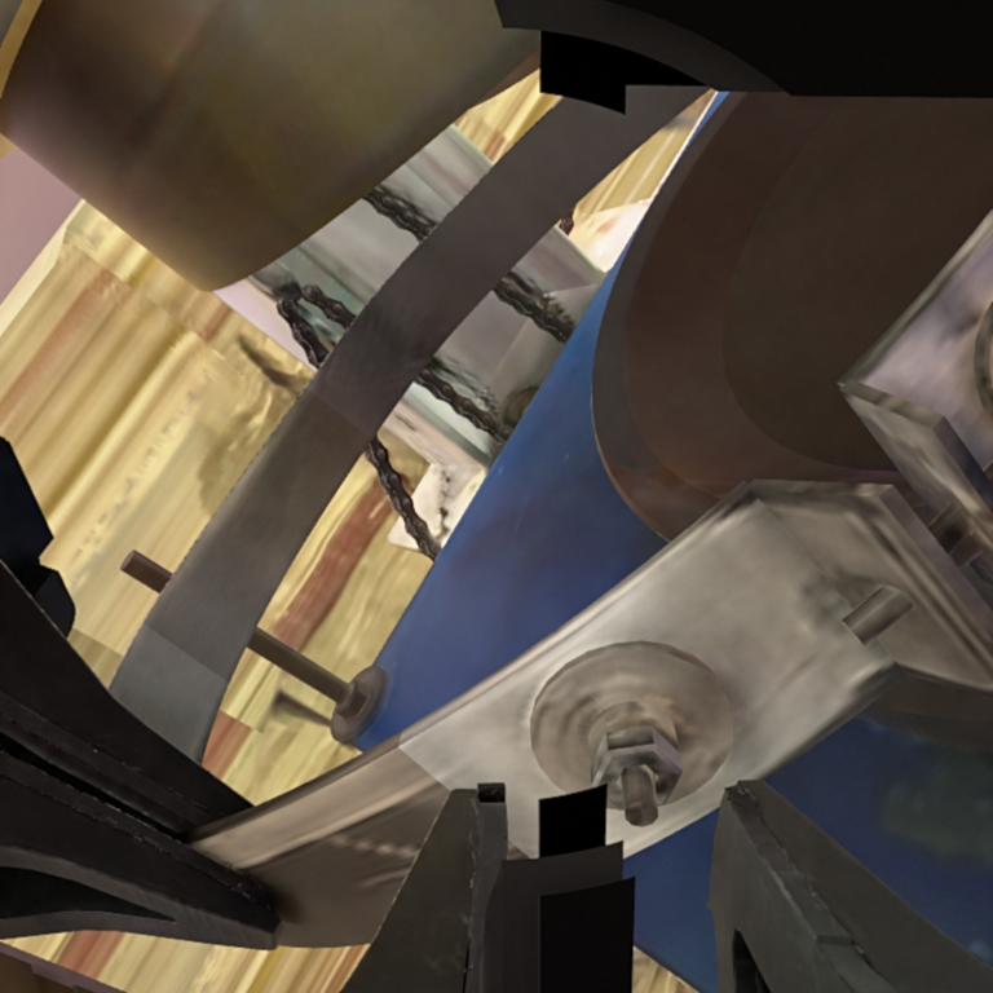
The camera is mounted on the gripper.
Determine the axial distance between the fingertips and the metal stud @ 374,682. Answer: 0.288m
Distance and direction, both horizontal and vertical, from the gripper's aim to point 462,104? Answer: left by 0.015m, then up by 0.062m
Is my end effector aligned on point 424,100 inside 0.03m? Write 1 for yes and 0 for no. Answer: 0
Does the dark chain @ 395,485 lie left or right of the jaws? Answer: left
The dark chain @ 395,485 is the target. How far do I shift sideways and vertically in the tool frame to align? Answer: left by 0.057m, then down by 0.147m
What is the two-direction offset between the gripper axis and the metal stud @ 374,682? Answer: left by 0.062m, then down by 0.199m
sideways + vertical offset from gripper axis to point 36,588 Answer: left by 0.101m, then down by 0.035m
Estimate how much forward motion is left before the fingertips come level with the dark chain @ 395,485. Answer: 0.366m
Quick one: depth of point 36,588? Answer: 0.213m
